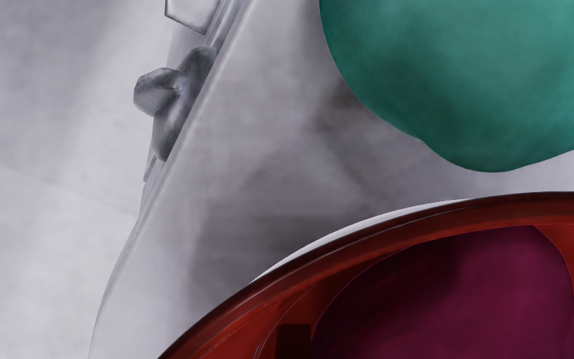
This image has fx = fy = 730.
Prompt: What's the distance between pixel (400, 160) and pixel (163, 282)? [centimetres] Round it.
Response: approx 7 cm

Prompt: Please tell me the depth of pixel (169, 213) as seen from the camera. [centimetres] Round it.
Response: About 19 cm from the camera.

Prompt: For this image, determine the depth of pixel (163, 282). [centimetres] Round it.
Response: Depth: 20 cm.

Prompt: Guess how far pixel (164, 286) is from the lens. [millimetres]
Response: The depth is 199 mm.

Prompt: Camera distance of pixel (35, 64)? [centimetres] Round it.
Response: Roughly 60 cm.

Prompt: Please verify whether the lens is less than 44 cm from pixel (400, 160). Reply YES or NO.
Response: YES

